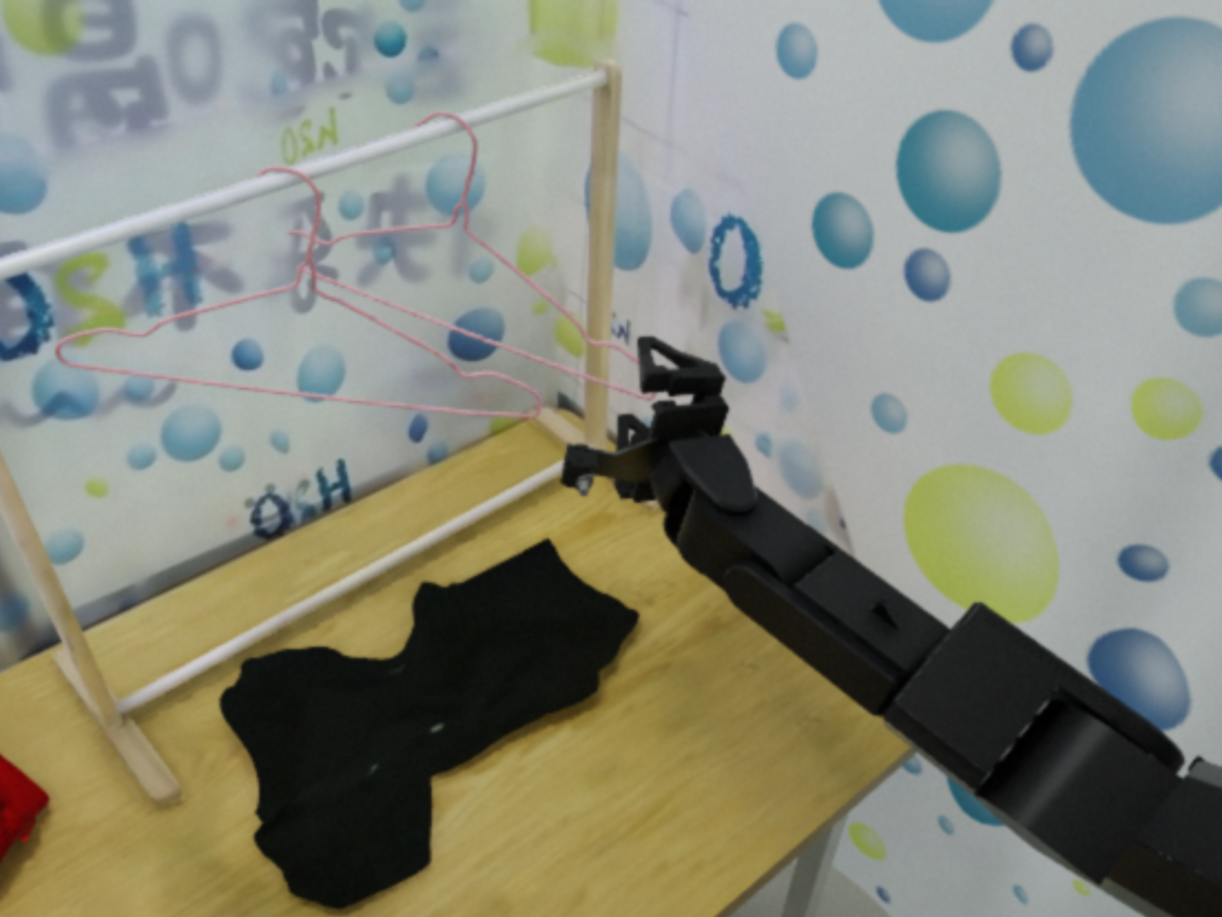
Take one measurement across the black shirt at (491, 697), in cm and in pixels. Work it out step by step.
Real span ≈ 35.8 cm
Edge pixels: (259, 799), (624, 640)
Span in the image = √((624 − 259)² + (799 − 640)²) = 398 px
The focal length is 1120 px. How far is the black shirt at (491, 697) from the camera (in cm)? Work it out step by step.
Depth = focal length × real span ÷ span in the image = 1120 × 35.8 ÷ 398 = 100.7 cm
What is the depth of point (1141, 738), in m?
0.718
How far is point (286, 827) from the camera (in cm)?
91.1
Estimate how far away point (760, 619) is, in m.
0.834
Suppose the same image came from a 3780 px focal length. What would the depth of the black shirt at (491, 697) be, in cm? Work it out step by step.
Depth = focal length × real span ÷ span in the image = 3780 × 35.8 ÷ 398 = 340.0 cm
